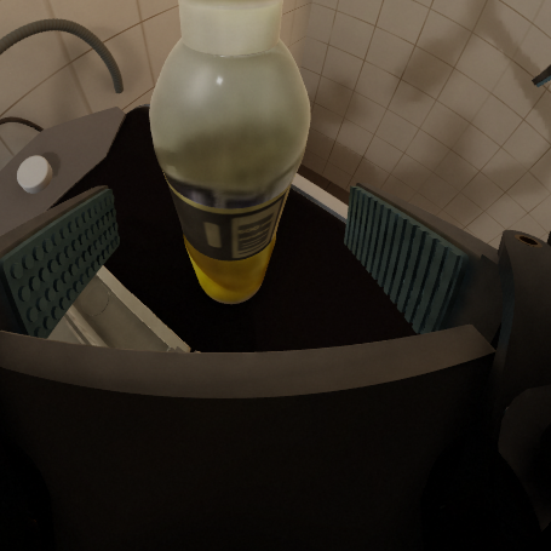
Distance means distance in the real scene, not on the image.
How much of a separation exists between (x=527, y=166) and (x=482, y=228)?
41.1 cm

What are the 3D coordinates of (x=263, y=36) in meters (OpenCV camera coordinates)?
(-0.001, -0.058, 0.056)

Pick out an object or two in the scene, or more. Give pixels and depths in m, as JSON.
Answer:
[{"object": "yellow detergent bottle", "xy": [239, 131], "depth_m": 0.072}]

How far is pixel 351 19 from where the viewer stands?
728 mm

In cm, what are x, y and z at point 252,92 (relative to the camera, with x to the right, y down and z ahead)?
(-0.5, -4.7, 6.6)

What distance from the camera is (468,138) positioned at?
0.876 meters

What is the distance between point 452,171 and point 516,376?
1328mm

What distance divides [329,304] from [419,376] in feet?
0.812

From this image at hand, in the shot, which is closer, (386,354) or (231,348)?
(386,354)

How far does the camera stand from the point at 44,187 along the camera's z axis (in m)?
0.250

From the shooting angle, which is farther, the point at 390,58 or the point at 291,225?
the point at 390,58

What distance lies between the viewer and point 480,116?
2.540 ft

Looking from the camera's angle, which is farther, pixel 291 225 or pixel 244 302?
pixel 291 225

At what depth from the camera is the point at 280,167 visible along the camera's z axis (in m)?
0.090

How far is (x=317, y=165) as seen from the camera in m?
1.484

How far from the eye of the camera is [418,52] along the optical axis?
2.347 ft

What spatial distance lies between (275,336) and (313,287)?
0.184 ft

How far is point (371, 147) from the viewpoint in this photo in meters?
1.193
